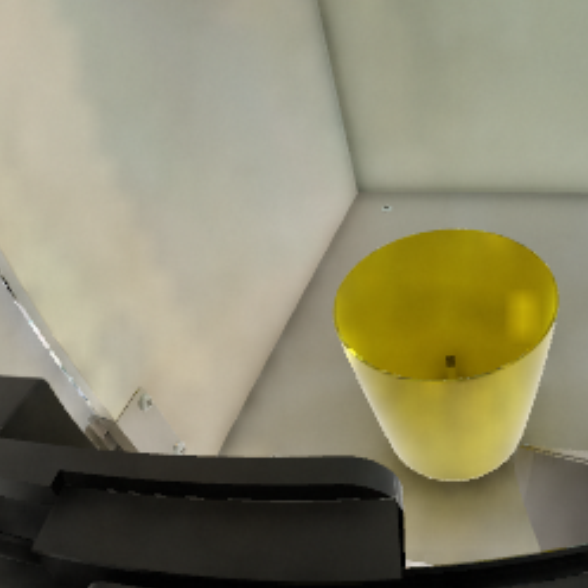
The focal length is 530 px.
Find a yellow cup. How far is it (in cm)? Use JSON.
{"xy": [449, 309], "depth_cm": 22.5}
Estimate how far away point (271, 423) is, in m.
0.245
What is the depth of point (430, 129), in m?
0.368
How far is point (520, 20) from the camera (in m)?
0.303
